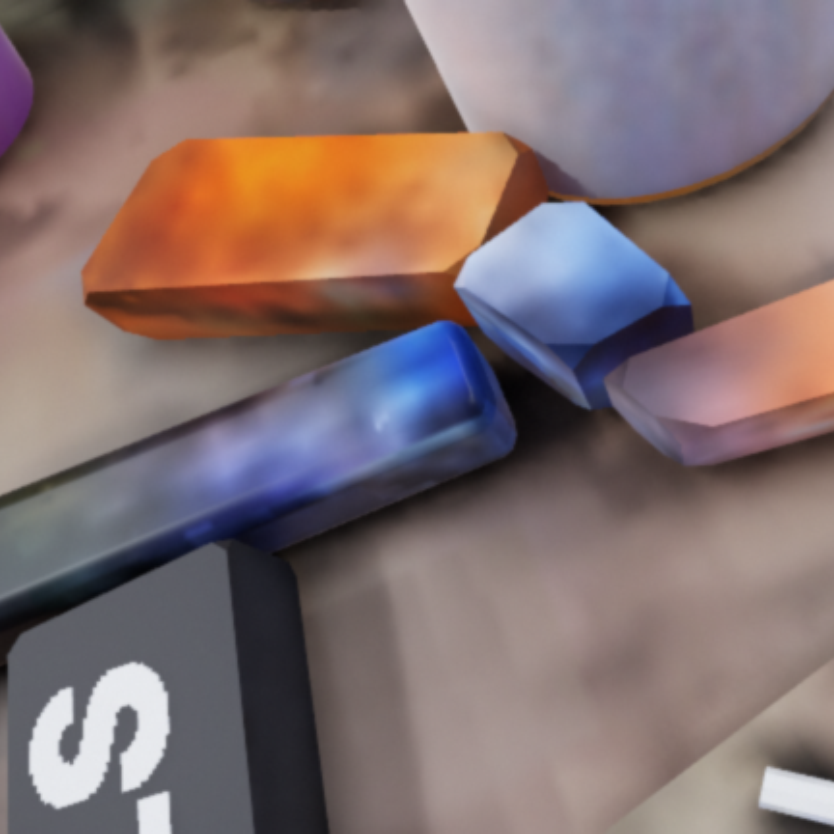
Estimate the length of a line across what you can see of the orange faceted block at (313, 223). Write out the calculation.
Real size ≈ 3.0 cm
Opposite edges: (311, 137), (317, 333)
Size in the image = sqrt((317 - 311)^2 + (333 - 137)^2) = 196 px
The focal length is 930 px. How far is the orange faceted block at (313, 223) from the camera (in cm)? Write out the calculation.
Depth = focal length * real size / size in the image = 930 * 3.0 / 196 = 14.2 cm
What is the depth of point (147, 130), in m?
0.178
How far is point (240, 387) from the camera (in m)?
0.153
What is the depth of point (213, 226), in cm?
14.1
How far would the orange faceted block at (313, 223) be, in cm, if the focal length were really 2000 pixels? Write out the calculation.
Depth = focal length * real size / size in the image = 2000 * 3.0 / 196 = 30.6 cm
